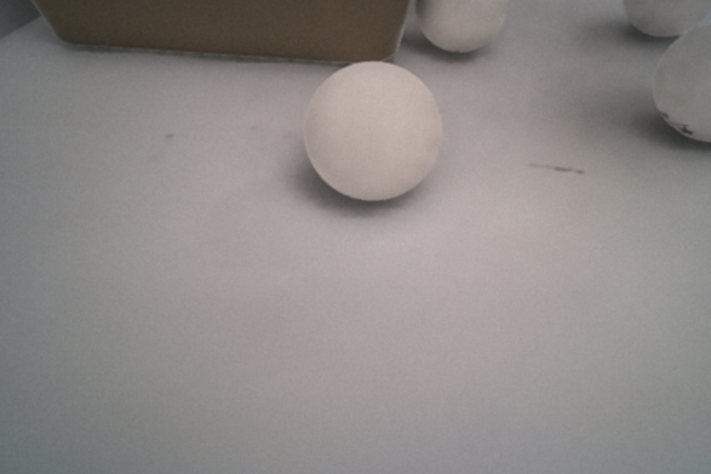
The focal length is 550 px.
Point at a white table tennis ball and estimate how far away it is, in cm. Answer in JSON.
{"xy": [373, 153], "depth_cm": 14.3}
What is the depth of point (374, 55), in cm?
23.6
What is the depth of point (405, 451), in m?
0.108
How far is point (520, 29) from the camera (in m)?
0.277
